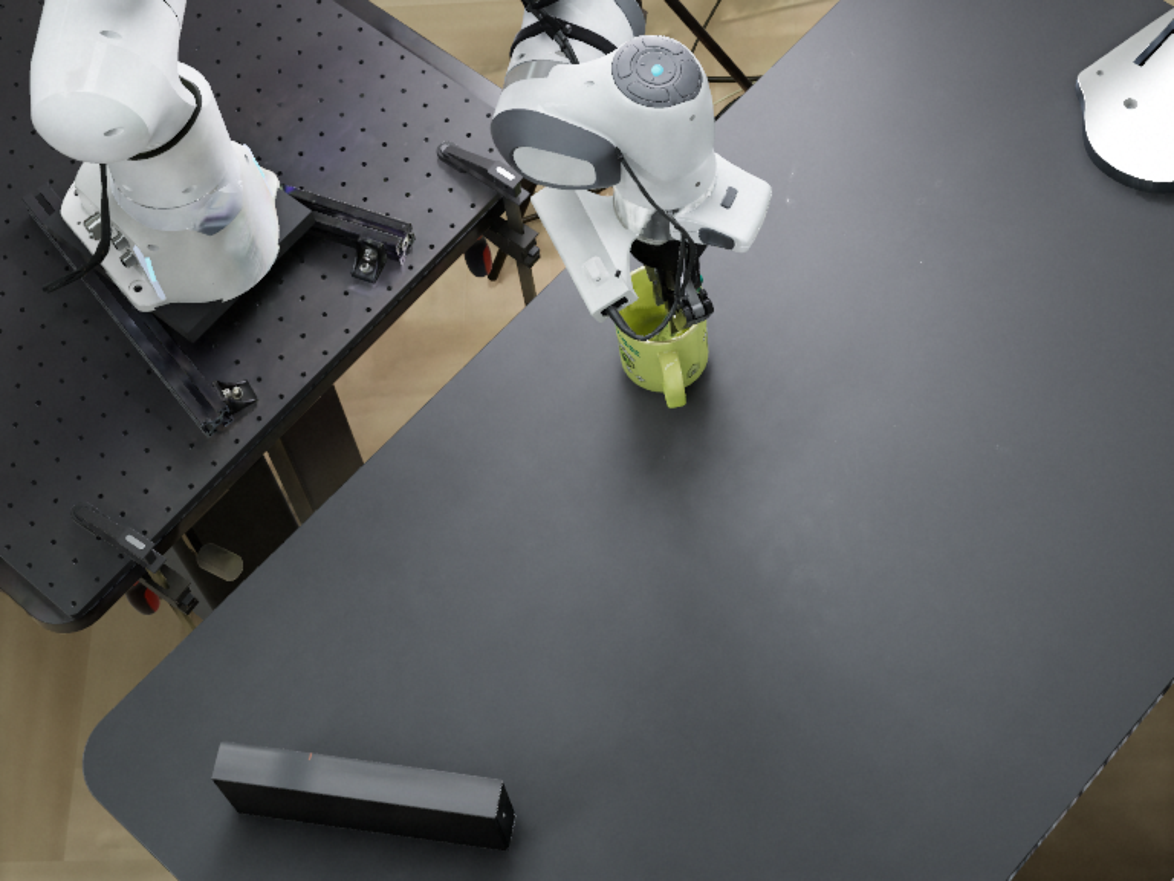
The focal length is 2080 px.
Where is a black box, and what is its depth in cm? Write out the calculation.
Position in the image: (421, 791)
Edges: (212, 773), (515, 817)
Apparent span = √((515 − 212)² + (817 − 773)²) = 306 px
Physical span ≈ 25.5 cm
Distance = focal length × physical span ÷ apparent span = 2080 × 25.5 ÷ 306 = 173.3 cm
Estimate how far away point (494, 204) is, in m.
2.057
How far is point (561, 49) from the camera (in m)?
1.667
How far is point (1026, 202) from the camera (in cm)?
204.1
